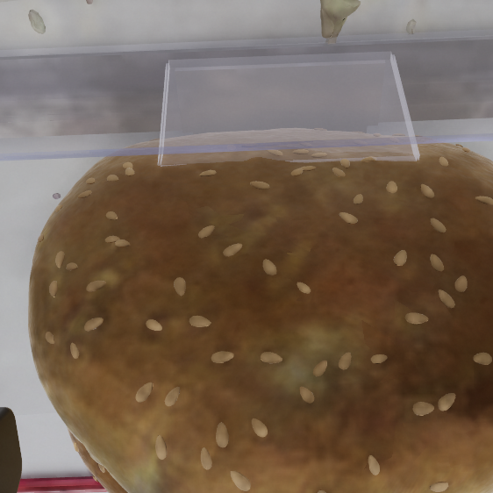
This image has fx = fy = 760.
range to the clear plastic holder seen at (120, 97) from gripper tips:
0.069 m
